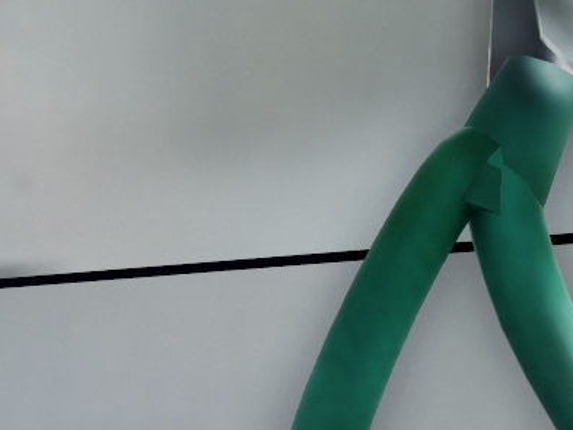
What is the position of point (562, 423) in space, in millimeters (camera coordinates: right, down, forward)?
(39, 30, 109)

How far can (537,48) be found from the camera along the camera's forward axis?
12.2cm

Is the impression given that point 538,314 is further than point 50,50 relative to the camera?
No

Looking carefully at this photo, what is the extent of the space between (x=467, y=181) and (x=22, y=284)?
7.5 cm

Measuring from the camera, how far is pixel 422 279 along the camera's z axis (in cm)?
11.3

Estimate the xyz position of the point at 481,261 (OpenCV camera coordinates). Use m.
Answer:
(0.029, 0.007, 0.115)

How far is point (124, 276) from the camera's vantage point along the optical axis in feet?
0.419

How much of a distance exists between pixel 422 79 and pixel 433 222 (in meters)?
0.029

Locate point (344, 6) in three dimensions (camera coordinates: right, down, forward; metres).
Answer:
(0.010, -0.036, 0.133)

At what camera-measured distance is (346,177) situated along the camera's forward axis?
0.418 feet

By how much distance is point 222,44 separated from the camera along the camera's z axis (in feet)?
0.439

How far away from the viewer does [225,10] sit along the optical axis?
13.5cm

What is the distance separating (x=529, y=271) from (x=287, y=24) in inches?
2.31

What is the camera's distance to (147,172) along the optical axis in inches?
5.14

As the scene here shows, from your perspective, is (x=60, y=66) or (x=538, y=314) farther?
(x=60, y=66)

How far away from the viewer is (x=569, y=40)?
11.9 centimetres

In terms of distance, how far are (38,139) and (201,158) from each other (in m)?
0.030

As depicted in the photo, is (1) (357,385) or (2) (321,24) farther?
(2) (321,24)

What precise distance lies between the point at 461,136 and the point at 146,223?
0.053 meters

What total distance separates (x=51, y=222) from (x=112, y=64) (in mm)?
30

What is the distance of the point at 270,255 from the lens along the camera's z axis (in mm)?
126
